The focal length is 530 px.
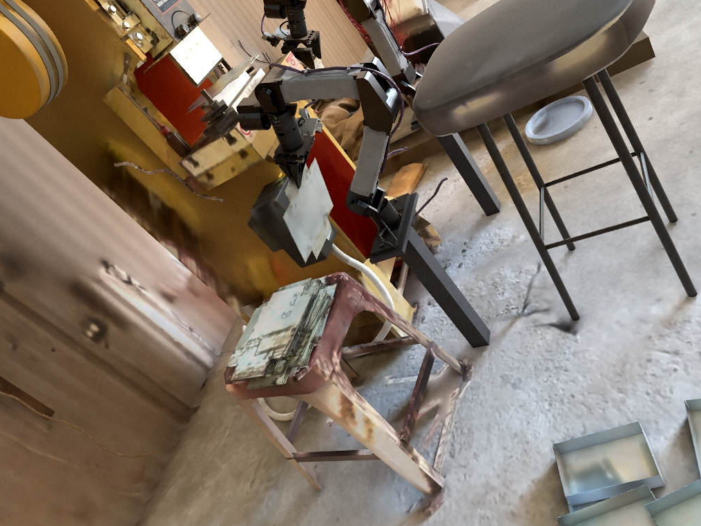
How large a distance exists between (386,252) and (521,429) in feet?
1.828

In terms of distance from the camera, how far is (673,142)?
1713 millimetres

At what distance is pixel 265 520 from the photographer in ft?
5.380

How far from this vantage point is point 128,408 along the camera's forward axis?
212.9 centimetres

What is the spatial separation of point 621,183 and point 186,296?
1861mm

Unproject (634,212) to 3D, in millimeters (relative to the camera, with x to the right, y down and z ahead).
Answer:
(853, -153, 1608)

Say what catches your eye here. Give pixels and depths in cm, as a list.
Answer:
- red stool (324,385): 120.4 cm
- grey metal sheet (305,226): 140.8 cm
- dark grey stool (525,54): 102.7 cm
- grey tray (594,475): 115.6 cm

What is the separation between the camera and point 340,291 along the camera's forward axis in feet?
4.322

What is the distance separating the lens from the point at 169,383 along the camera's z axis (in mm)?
2313

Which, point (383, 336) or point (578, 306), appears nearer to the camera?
point (578, 306)

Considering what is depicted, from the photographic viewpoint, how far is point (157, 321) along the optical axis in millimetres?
2344

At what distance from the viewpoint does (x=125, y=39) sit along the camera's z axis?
1.390m

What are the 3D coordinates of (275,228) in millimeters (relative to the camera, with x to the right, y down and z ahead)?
(-219, -101, 1555)

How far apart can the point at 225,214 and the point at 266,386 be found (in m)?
0.720

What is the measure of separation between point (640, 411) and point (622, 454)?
10.9cm

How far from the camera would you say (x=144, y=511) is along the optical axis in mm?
2039

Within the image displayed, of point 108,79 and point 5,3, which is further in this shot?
point 108,79
